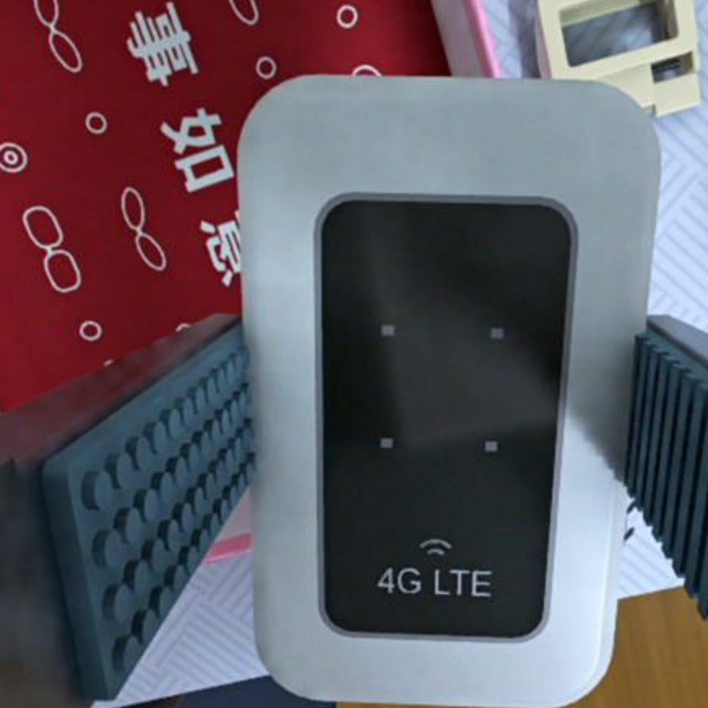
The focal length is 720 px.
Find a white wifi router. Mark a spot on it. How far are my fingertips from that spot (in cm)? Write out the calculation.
Where the fingertips would meet: at (439, 388), depth ≈ 11.4 cm
White wifi router: at (416, 387), depth ≈ 10.1 cm
Forward = object depth - fingertip depth = 10.1 - 11.4 = -1.3 cm
Right of the fingertips ≈ -0.4 cm
Down from the fingertips ≈ 0.1 cm
Straight-line distance = √(forward² + right² + down²) = √((-1.3)² + (-0.4)² + 0.1²) = 1.4 cm
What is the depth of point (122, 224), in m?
0.269
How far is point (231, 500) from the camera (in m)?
0.093
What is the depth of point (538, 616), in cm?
11.0
